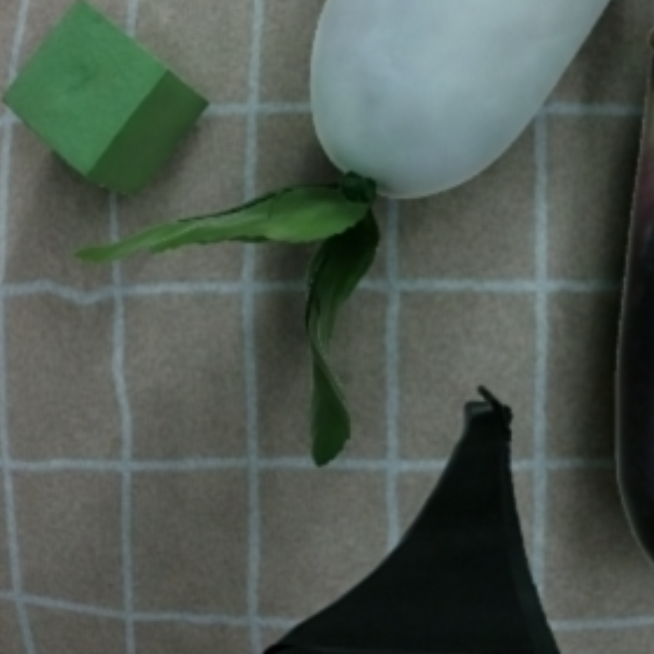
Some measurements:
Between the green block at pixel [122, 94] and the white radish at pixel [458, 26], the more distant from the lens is the green block.
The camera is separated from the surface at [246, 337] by 209 millimetres.
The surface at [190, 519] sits 213 millimetres from the camera.
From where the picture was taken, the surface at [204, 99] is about 202 millimetres away.
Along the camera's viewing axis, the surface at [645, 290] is 167 millimetres out.
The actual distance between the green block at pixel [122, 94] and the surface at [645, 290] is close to 132 millimetres.
